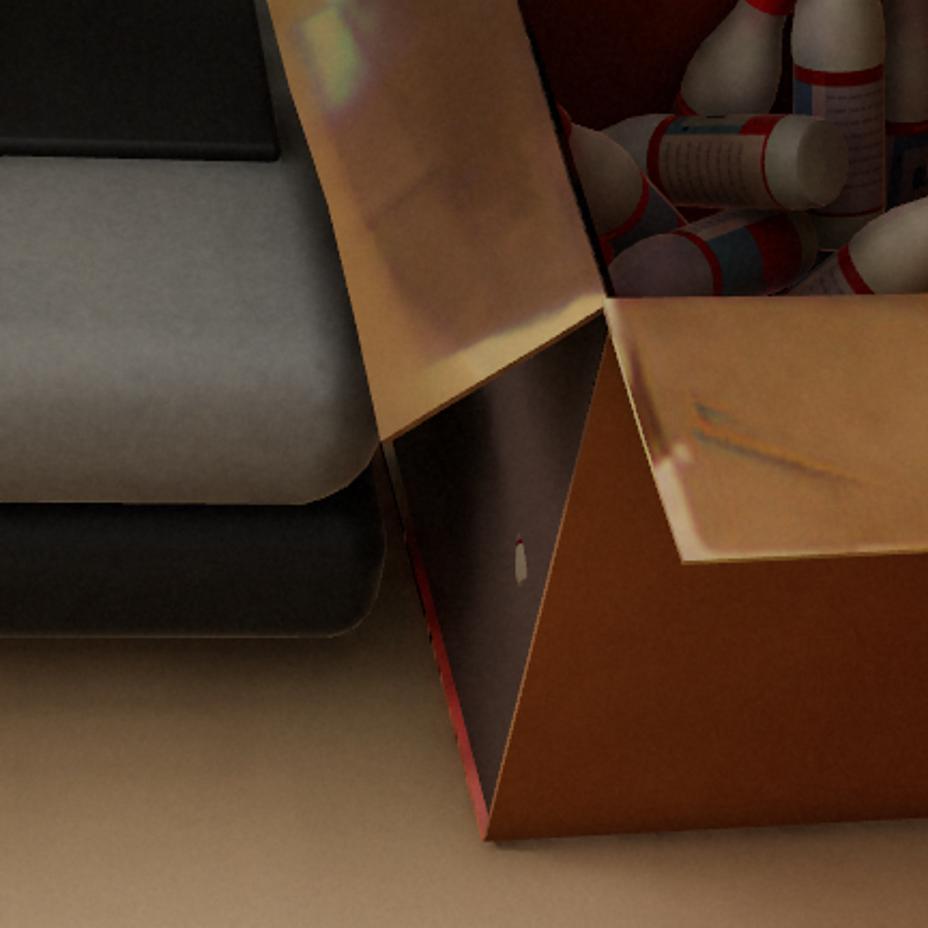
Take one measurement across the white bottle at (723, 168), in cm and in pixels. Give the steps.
Actual span ~ 4.0 cm
Endpoints: (723, 114), (723, 208)
Span in the image = 208 - 114 = 94 px
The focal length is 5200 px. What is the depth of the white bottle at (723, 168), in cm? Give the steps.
Depth = focal length * actual span / span in the image = 5200 * 4.0 / 94 = 221.3 cm
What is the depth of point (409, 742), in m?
2.250
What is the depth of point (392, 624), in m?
2.298
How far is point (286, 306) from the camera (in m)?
2.141
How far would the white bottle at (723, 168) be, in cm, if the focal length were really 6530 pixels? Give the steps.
Depth = focal length * actual span / span in the image = 6530 * 4.0 / 94 = 277.9 cm
